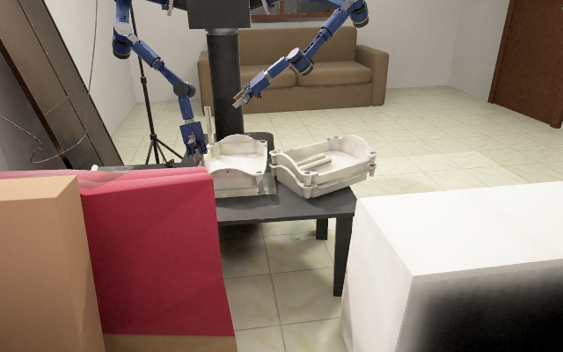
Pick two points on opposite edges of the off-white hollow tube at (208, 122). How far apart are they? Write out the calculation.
True size ≈ 18.0 cm
Edge pixels: (206, 106), (211, 145)
Size in pixels = √((211 - 206)² + (145 - 106)²) = 39 px
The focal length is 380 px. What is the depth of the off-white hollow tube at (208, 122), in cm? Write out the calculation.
Distance from the camera = focal length · true size / size in pixels = 380 · 18.0 / 39 = 175.4 cm
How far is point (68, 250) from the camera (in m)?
0.95
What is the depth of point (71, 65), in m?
2.32
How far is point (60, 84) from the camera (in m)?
2.05
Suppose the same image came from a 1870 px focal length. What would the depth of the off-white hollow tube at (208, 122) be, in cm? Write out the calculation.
Distance from the camera = focal length · true size / size in pixels = 1870 · 18.0 / 39 = 863.1 cm
